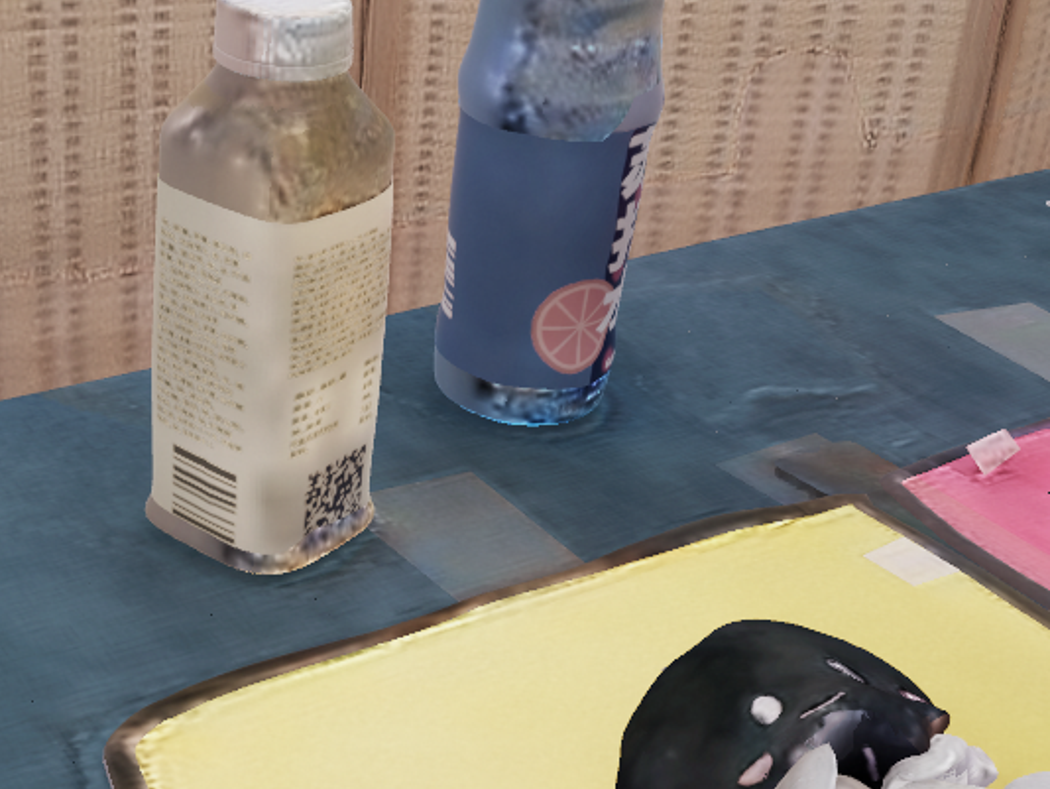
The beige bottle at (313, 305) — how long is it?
about 154 mm

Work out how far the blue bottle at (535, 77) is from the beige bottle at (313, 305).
about 131 mm

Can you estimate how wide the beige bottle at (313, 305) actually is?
about 71 mm

